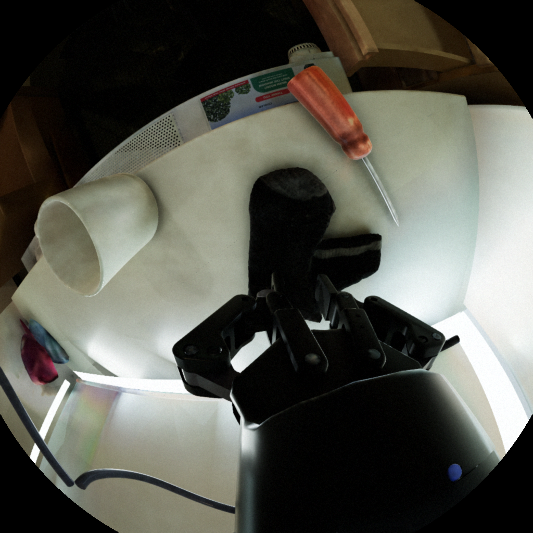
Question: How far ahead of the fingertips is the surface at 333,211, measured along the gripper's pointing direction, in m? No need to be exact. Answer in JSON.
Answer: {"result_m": 0.03}

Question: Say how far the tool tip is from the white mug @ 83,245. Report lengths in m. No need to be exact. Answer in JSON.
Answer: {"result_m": 0.23}

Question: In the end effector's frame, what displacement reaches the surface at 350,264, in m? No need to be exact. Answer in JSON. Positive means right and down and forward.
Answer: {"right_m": 0.06, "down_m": -0.01, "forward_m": 0.03}

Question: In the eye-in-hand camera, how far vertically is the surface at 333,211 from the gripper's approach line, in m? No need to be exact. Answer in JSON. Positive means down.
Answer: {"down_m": -0.06}

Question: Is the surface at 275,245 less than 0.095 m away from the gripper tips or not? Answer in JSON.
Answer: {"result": true}

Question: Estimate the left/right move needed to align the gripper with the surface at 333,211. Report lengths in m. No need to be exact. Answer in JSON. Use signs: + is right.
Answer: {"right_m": 0.03}

